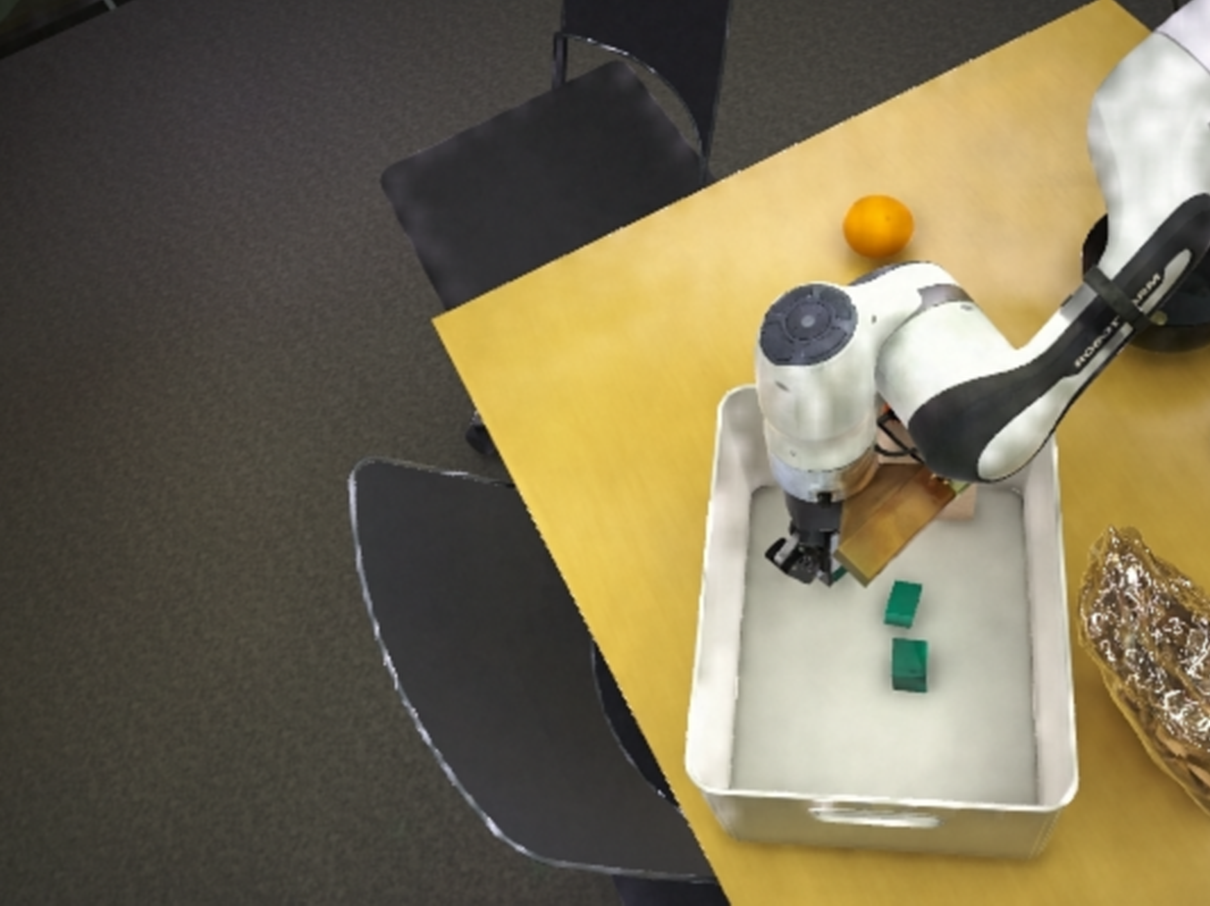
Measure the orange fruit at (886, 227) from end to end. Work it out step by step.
Actual size ≈ 7.6 cm
Opposite edges: (842, 227), (914, 227)
Size in pixels = 914 - 842 = 72 px
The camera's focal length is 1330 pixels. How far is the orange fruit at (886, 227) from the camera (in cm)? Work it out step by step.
Distance = focal length · actual size / size in pixels = 1330 · 7.6 / 72 = 140.4 cm
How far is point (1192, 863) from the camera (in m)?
1.064
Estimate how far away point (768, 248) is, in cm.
150.2
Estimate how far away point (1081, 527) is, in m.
1.242
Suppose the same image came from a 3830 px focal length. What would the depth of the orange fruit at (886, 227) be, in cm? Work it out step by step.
Distance = focal length · actual size / size in pixels = 3830 · 7.6 / 72 = 404.3 cm
